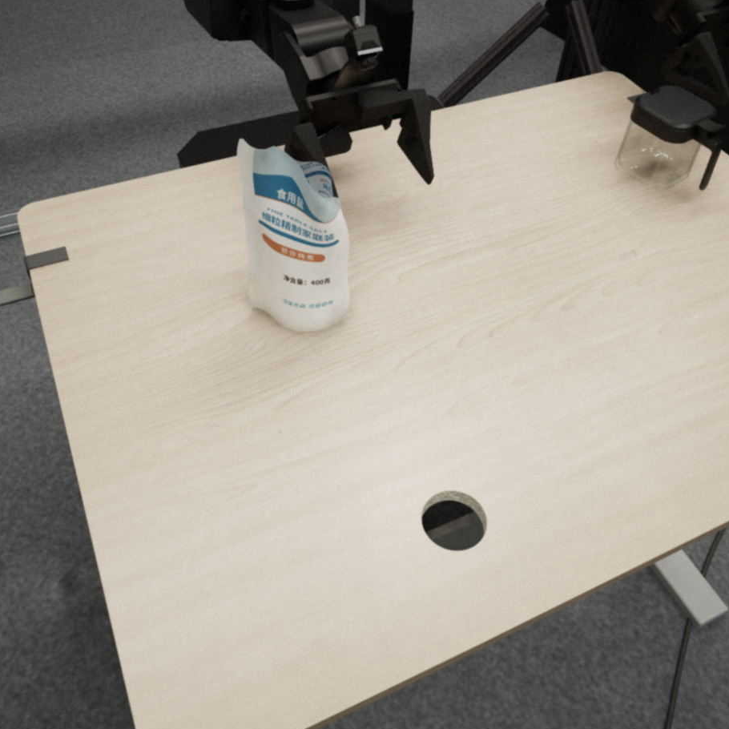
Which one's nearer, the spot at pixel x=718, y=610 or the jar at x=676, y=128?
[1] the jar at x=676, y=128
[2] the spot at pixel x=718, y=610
[1]
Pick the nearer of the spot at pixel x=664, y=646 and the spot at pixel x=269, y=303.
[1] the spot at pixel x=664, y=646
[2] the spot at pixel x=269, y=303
[2]
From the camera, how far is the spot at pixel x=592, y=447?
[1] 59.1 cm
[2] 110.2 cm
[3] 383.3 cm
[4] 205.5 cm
[1]
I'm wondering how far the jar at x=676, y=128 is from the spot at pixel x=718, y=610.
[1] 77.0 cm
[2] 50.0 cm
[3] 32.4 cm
[1]
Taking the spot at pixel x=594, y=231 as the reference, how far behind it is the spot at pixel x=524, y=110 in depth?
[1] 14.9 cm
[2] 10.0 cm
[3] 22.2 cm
[1]
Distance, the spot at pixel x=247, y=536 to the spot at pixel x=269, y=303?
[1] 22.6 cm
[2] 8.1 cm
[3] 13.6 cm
[1]
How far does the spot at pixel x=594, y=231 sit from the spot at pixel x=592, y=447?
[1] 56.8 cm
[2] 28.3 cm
[2]
